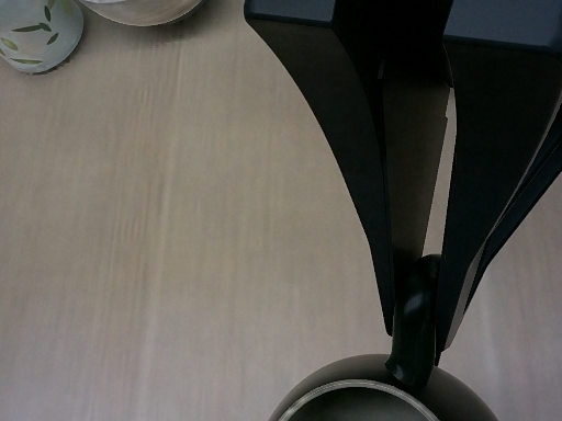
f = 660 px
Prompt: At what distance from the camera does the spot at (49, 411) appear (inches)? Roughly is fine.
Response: 15 in

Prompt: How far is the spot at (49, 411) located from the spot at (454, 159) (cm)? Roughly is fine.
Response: 31 cm

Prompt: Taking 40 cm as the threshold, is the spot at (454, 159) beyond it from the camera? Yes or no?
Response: no

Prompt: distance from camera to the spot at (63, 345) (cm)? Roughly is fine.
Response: 39 cm

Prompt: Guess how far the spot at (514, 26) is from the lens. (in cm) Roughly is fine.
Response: 11 cm

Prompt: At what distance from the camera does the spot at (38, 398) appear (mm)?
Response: 384 mm

